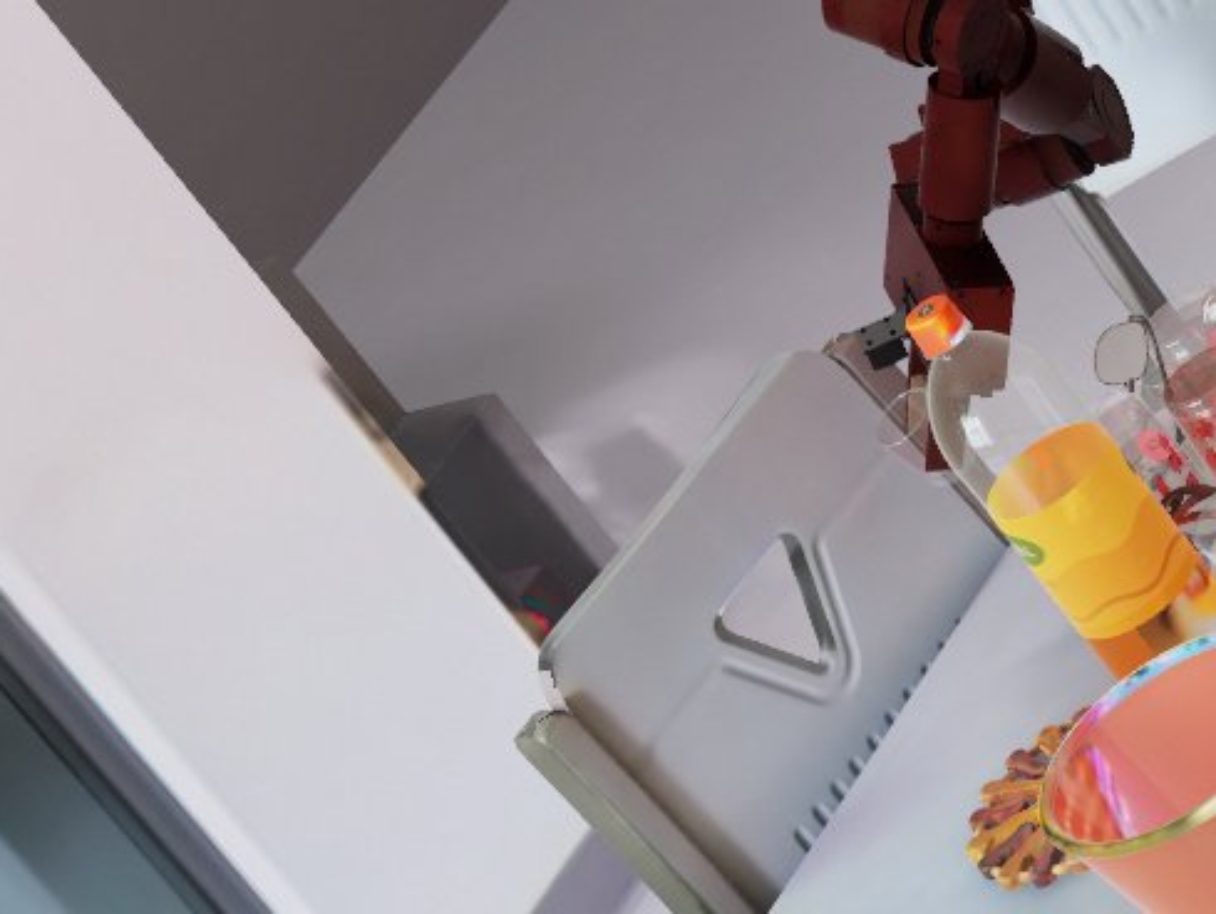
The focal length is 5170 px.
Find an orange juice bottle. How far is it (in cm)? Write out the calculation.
Location: (1033, 418)
Edges: (1009, 541), (1123, 457)
Size in pixels = sqrt((1123 - 1009)**2 + (541 - 457)**2) = 142 px
Actual size ~ 8.4 cm
Depth = focal length * actual size / size in pixels = 5170 * 8.4 / 142 = 305.8 cm
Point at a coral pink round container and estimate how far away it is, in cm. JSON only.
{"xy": [1137, 788], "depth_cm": 287.0}
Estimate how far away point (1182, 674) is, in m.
2.864
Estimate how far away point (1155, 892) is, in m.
2.759
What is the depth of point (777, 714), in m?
3.261
